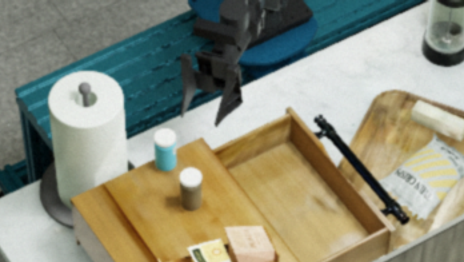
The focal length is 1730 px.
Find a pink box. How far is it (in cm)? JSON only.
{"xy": [246, 253], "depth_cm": 319.5}
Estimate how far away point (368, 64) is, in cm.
375.2
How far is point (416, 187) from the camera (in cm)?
351.6
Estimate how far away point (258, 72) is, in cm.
383.0
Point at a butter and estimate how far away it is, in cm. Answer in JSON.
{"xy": [448, 122], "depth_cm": 359.5}
